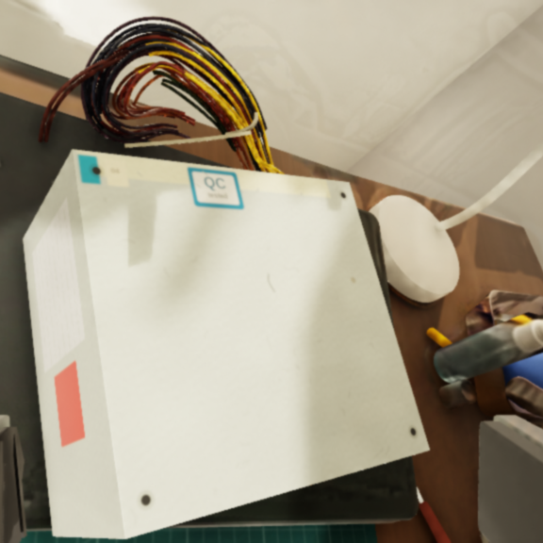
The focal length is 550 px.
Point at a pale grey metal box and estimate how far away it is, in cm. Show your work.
Location: (198, 333)
Endpoints: (143, 157), (244, 504)
Span in the image = √((244 - 143)² + (504 - 157)²) = 361 px
Real span ≈ 14.6 cm
Distance from the camera = focal length × real span / span in the image = 550 × 14.6 / 361 = 22.2 cm
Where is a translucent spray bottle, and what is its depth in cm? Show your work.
Location: (518, 342)
Endpoints: (435, 367), (541, 330)
Span in the image = √((541 - 435)² + (367 - 330)²) = 112 px
Real span ≈ 9.2 cm
Distance from the camera = focal length × real span / span in the image = 550 × 9.2 / 112 = 45.2 cm
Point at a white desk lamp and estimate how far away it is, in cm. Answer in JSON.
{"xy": [417, 261], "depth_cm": 50.0}
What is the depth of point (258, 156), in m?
0.330
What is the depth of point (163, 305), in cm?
21.8
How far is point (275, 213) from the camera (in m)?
0.270
